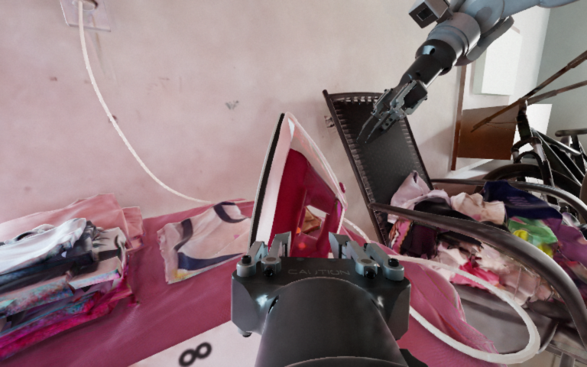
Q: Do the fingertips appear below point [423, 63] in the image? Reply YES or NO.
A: YES.
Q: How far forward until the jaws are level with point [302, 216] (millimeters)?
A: Estimated 54 millimeters.
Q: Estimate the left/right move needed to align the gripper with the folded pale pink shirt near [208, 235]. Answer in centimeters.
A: Estimate: 19.8 centimeters left.
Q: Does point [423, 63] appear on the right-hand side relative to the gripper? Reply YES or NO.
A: YES
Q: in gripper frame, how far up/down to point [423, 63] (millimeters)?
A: The gripper should go 254 millimeters up.
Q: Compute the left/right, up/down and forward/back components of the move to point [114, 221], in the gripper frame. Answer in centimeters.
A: You'd move 35.9 centimeters left, 2.4 centimeters down and 15.5 centimeters forward.
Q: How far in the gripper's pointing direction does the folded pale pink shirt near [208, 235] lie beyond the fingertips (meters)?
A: Around 0.193 meters forward.
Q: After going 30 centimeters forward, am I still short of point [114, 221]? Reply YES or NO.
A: NO
